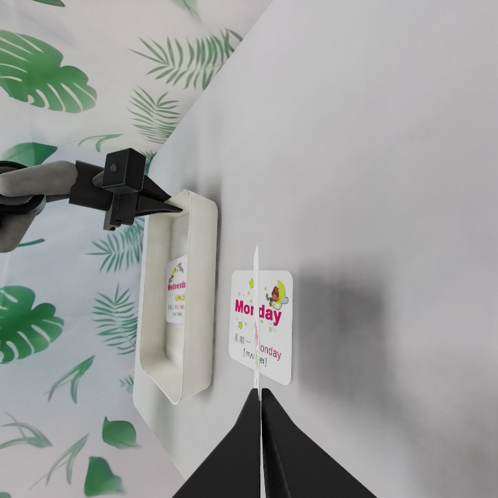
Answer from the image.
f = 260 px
The white storage bin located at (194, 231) is located 232mm from the end effector's fingertips.
